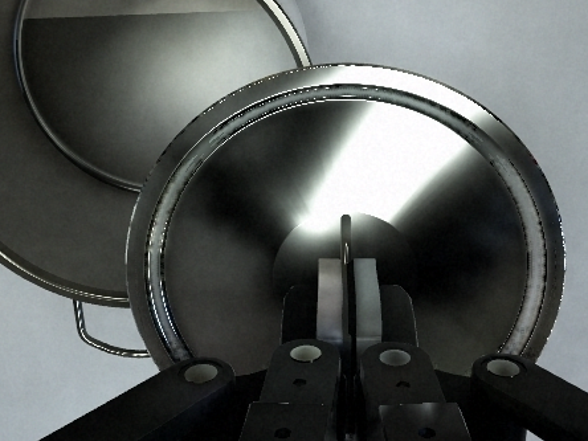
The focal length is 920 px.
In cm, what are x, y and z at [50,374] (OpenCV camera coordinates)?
(-8.5, 5.4, 32.7)

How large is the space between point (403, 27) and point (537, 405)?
15.8cm

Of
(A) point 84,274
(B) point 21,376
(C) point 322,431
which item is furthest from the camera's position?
(B) point 21,376

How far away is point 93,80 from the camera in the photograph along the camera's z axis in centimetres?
28.4

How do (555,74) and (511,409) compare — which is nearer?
(511,409)

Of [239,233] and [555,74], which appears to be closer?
[239,233]

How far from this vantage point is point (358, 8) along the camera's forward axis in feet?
0.902

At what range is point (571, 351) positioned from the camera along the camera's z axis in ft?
1.056

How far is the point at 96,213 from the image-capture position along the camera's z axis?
27.7 centimetres

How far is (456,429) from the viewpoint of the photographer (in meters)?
0.134

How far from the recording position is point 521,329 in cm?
21.5

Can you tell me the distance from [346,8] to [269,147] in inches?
3.53

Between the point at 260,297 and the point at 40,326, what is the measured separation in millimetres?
132

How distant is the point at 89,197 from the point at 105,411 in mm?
145

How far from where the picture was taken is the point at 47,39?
0.279m

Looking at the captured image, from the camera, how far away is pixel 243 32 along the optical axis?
27.7 cm

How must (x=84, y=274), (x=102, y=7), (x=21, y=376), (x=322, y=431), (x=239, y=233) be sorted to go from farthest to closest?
(x=21, y=376) → (x=102, y=7) → (x=84, y=274) → (x=239, y=233) → (x=322, y=431)

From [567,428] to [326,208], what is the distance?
82mm

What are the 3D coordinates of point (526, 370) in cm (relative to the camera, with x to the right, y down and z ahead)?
(4.0, 2.5, 15.6)

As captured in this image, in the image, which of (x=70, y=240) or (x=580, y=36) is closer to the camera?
(x=70, y=240)

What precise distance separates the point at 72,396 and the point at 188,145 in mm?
163

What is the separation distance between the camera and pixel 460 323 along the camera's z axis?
215mm

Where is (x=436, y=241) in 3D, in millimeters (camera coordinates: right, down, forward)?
(32, 5, 207)
